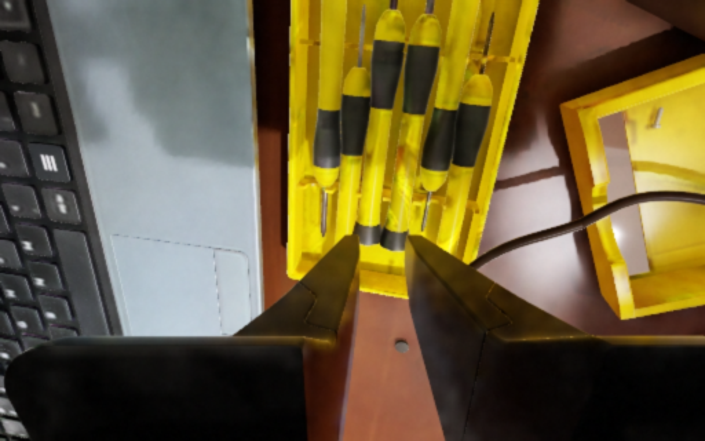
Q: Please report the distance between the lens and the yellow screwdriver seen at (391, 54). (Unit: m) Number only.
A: 0.126
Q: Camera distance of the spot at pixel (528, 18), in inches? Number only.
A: 4.5
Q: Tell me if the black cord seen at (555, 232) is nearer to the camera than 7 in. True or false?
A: True
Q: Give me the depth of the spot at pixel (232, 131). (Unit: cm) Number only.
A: 13.7
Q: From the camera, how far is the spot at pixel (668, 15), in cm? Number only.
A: 11.3
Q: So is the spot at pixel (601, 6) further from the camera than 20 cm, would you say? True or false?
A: False
